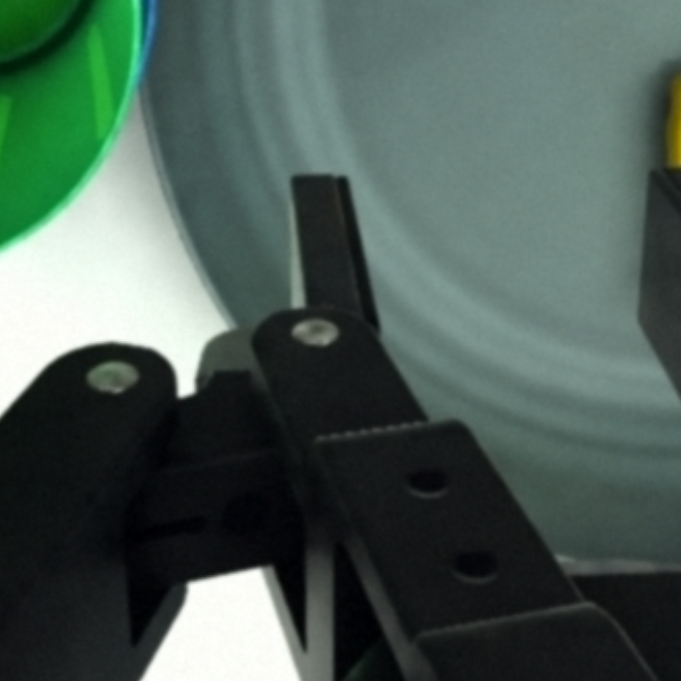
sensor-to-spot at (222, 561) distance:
12.6 centimeters
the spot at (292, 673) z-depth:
35.8 centimeters
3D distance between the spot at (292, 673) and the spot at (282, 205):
13.2 centimeters
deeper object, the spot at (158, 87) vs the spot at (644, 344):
the spot at (644, 344)
